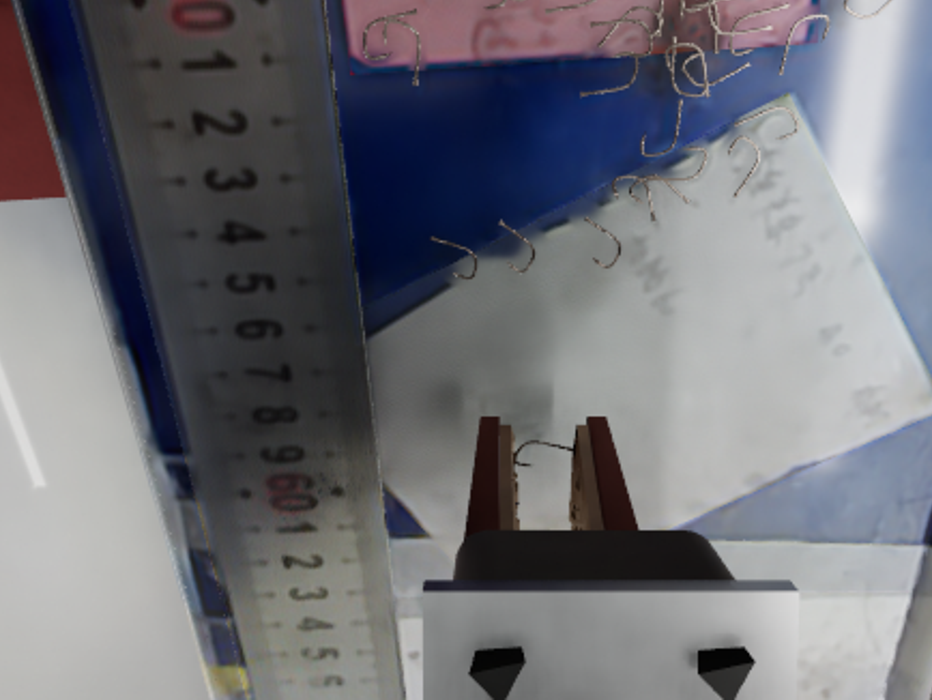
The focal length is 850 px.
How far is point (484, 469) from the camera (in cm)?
13.9
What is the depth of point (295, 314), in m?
0.161
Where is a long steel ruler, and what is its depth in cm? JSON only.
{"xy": [185, 20], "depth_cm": 13.6}
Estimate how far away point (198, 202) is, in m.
0.151
